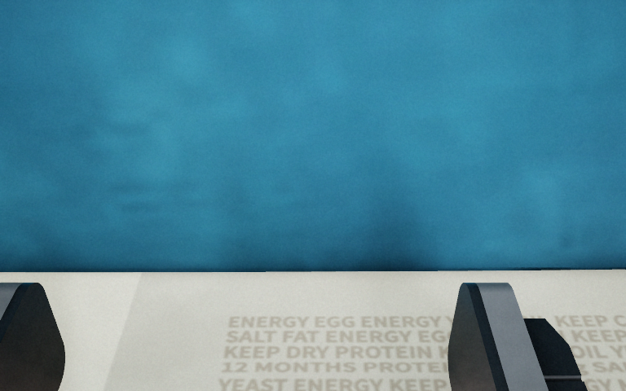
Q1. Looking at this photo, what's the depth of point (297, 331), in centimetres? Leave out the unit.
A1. 12.6

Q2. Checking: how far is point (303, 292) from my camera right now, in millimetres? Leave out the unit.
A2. 134

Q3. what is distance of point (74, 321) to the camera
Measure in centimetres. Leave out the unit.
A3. 12.9

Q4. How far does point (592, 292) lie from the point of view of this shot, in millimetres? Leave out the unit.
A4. 132

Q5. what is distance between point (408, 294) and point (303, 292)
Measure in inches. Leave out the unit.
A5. 0.9

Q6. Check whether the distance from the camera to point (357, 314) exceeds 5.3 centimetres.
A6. Yes

